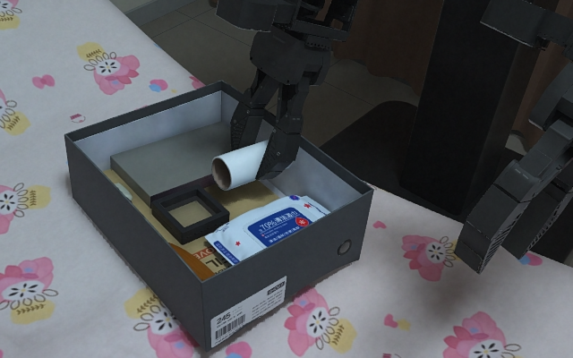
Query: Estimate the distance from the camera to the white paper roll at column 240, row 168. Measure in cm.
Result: 74.8
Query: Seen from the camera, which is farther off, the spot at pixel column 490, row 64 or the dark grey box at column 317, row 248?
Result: spot at pixel column 490, row 64
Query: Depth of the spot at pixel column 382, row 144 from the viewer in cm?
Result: 145.8
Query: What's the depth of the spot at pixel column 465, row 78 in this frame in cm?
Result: 111.6
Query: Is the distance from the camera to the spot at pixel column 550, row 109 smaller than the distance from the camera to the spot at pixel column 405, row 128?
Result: Yes.
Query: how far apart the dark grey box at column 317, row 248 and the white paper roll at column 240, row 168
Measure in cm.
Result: 14.0
